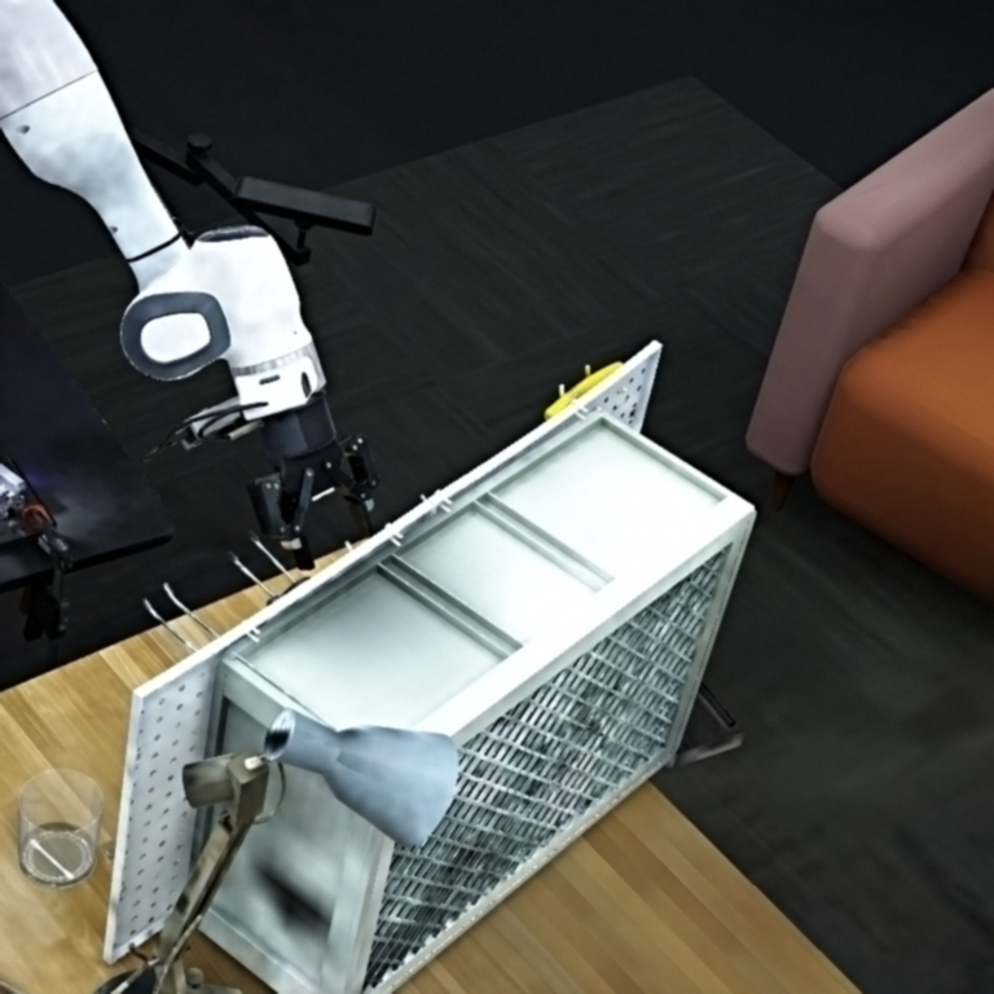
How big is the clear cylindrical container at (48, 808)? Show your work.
Physical size ~ 12.4 cm
Edge pixels: (58, 889), (61, 769)
Size in pixels = sqrt((61 - 58)**2 + (889 - 769)**2) = 120 px
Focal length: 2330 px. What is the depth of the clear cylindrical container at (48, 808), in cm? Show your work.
Distance = focal length * physical size / size in pixels = 2330 * 12.4 / 120 = 240.8 cm
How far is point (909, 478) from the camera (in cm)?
388.3
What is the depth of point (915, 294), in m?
4.068
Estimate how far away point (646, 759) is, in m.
2.651
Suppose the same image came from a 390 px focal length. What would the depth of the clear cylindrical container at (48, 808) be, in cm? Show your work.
Distance = focal length * physical size / size in pixels = 390 * 12.4 / 120 = 40.3 cm
